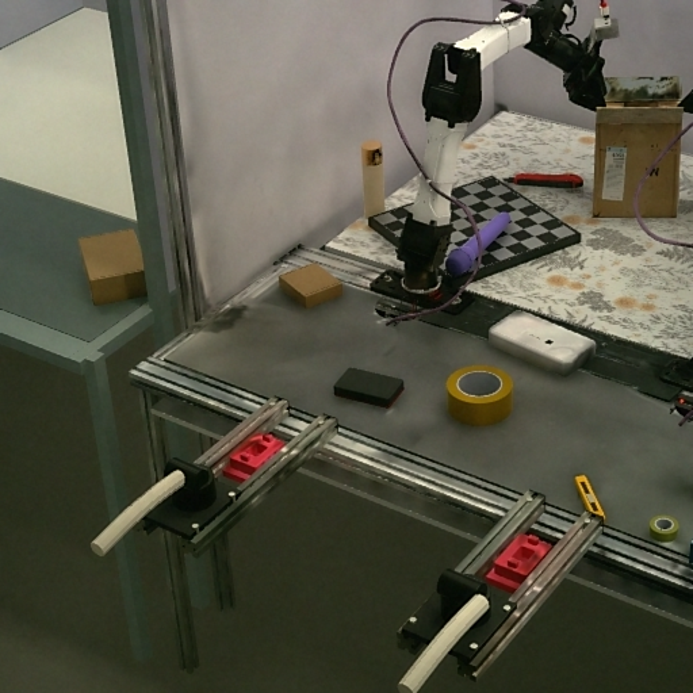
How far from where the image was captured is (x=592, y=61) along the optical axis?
3235 mm

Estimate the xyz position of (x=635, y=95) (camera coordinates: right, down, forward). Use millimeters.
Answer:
(574, -498, 3270)

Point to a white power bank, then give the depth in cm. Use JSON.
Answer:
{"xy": [538, 351], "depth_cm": 288.6}

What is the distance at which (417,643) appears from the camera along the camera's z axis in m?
2.325

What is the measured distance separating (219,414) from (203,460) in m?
0.210

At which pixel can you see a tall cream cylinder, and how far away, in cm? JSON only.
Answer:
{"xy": [371, 190], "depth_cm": 332.2}

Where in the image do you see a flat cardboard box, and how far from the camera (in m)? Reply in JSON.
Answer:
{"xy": [303, 291], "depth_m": 3.102}

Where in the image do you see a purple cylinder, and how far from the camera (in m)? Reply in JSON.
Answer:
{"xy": [458, 263], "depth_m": 3.093}

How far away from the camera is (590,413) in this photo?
2.778 meters

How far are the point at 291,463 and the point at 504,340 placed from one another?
49.3 cm

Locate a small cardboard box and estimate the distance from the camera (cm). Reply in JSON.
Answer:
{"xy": [115, 280], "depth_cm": 313.3}

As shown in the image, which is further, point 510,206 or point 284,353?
point 510,206

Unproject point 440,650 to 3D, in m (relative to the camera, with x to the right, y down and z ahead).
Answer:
(0.124, 0.401, 2.171)

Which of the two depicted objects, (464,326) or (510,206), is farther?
(510,206)

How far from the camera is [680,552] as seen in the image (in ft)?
8.109

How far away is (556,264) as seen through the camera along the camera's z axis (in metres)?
3.182

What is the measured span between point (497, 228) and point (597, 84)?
334 millimetres

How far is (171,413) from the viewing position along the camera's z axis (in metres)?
2.971

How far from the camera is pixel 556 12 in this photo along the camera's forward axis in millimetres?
3151

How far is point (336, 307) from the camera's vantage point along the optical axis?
3102 mm

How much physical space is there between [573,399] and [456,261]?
16.38 inches

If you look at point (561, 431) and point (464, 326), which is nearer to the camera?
point (561, 431)
